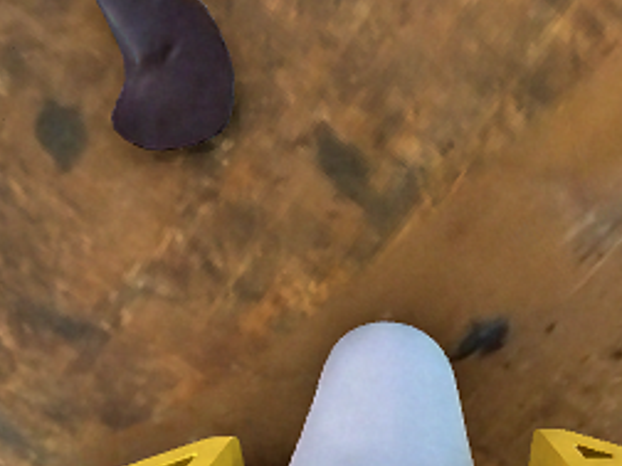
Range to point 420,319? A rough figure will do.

Somewhere near 10 cm.

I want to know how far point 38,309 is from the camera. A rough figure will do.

I'd say 11 cm.

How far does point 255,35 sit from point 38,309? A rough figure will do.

Approximately 7 cm.

